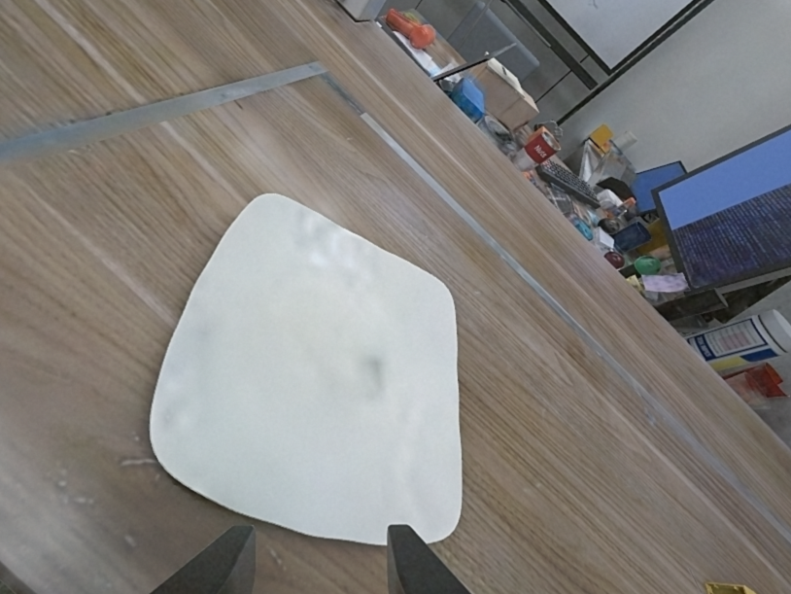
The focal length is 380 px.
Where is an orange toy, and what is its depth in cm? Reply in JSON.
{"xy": [420, 39], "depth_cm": 107.4}
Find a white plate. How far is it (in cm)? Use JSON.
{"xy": [286, 402], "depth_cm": 23.3}
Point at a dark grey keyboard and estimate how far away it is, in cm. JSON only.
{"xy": [563, 176], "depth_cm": 117.9}
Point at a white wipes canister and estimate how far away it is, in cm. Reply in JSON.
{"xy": [729, 347], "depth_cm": 94.7}
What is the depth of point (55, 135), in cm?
24.5
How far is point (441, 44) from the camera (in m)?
1.277
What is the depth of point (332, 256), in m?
0.309
